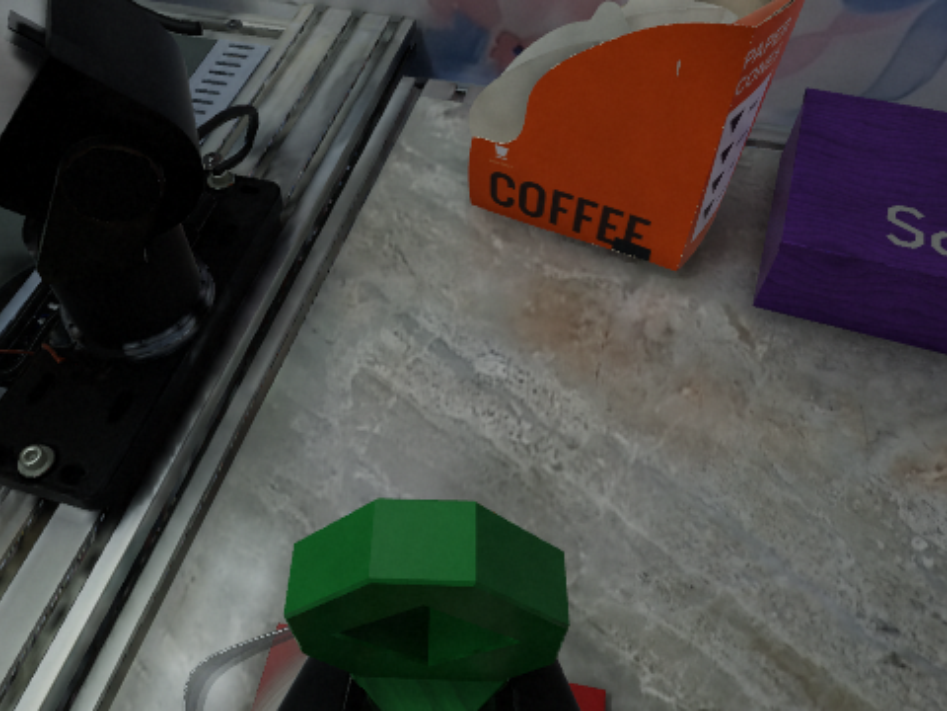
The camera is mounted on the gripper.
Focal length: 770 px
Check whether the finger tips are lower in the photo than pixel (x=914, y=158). Yes
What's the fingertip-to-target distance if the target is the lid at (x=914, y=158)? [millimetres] About 392 mm
